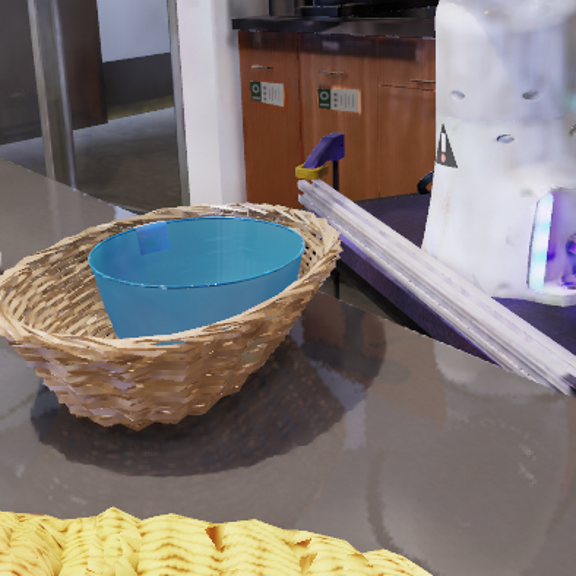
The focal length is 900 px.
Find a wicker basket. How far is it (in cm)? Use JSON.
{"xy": [103, 391], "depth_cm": 39.7}
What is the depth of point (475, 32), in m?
0.686
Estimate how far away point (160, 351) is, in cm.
37.1
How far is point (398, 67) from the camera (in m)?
2.697
